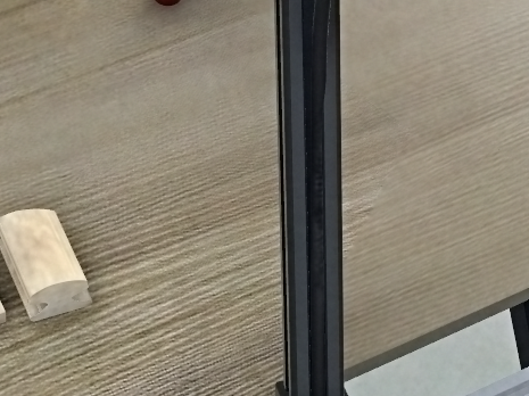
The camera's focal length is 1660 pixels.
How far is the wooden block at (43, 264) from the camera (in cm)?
86.7
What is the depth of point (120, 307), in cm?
86.3
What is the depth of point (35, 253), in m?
0.847
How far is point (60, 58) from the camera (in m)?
0.962
